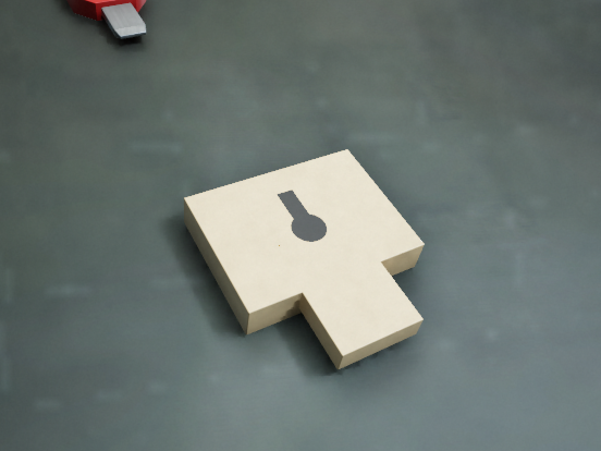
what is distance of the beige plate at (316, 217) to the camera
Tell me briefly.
It's 16.1 centimeters away.
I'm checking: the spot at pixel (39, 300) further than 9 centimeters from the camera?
yes
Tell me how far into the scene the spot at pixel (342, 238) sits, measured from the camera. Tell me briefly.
The spot at pixel (342, 238) sits about 15.8 centimeters away.
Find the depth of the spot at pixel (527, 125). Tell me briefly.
Close to 21.3 centimeters.
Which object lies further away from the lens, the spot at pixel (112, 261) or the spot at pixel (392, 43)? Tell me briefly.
Farther: the spot at pixel (392, 43)
